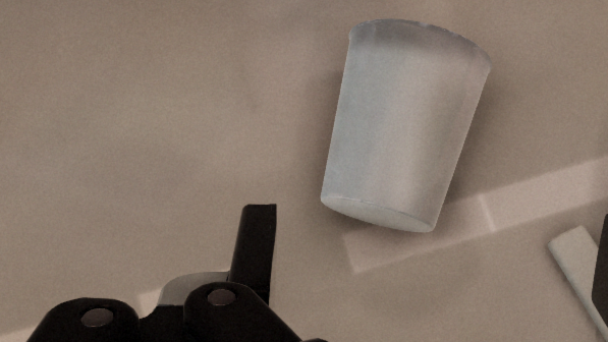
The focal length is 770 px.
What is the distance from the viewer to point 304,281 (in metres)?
0.238

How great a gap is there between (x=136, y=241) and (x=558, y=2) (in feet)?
0.533

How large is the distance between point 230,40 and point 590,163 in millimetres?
124

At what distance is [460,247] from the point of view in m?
0.241

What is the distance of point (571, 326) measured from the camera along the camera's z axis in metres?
0.235

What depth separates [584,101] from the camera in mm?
256

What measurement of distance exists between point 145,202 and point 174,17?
0.065 metres

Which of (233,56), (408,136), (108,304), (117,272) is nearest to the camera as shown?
(108,304)

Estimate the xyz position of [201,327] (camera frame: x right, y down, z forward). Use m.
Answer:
(-0.015, 0.023, 0.115)

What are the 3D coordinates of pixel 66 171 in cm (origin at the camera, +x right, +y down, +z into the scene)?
(-7.6, 0.0, 24.7)

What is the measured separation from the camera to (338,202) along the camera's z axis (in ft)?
0.724

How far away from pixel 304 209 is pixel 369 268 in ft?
0.090

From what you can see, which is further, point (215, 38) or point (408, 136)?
point (215, 38)

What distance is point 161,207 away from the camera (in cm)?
24.4

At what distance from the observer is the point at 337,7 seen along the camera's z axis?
0.265m

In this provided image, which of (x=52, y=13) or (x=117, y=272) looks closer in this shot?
(x=117, y=272)

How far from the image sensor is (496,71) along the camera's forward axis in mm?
259

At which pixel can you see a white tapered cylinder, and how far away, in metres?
(379, 181), 0.210 metres
